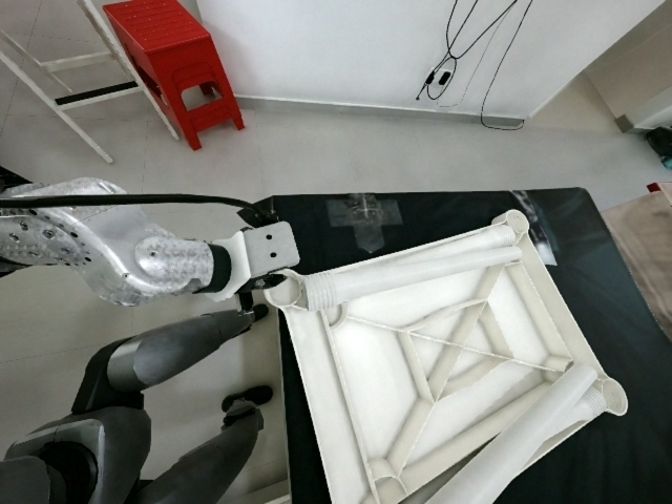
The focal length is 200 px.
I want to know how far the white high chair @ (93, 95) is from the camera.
908 millimetres

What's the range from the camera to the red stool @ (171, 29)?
842 millimetres

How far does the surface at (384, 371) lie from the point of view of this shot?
347 millimetres

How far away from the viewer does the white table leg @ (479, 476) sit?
272 millimetres

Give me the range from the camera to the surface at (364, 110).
1542 millimetres

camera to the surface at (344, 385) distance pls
299 millimetres

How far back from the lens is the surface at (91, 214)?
131 millimetres

